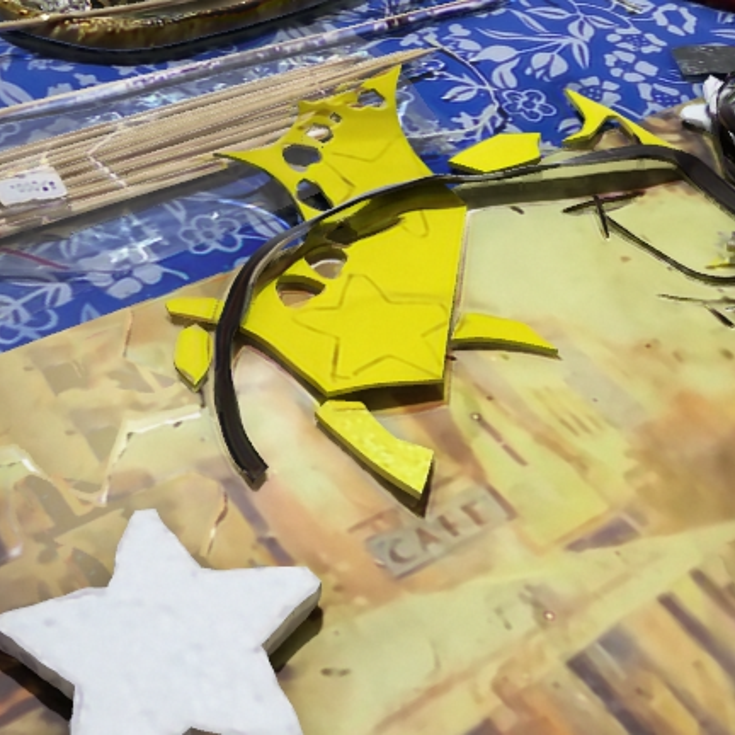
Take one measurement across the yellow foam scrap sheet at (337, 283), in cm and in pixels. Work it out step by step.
True size: about 6.0 cm
Edge pixels: (263, 273), (452, 300)
Size in pixels = sqrt((452 - 263)^2 + (300 - 273)^2) = 191 px
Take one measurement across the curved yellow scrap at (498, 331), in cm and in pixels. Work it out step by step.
True size: about 2.7 cm
Edge pixels: (454, 327), (540, 335)
Size in pixels = sqrt((540 - 454)^2 + (335 - 327)^2) = 86 px
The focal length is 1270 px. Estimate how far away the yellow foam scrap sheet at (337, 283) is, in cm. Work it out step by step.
Distance = focal length * true size / size in pixels = 1270 * 6.0 / 191 = 39.9 cm
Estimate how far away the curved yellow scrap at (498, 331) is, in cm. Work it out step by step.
Distance = focal length * true size / size in pixels = 1270 * 2.7 / 86 = 39.9 cm
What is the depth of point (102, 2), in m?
0.506
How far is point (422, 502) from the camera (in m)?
0.350
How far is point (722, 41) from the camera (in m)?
0.542
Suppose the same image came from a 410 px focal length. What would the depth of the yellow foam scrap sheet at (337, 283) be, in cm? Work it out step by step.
Distance = focal length * true size / size in pixels = 410 * 6.0 / 191 = 12.9 cm
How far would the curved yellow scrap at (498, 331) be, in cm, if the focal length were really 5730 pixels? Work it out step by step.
Distance = focal length * true size / size in pixels = 5730 * 2.7 / 86 = 179.9 cm
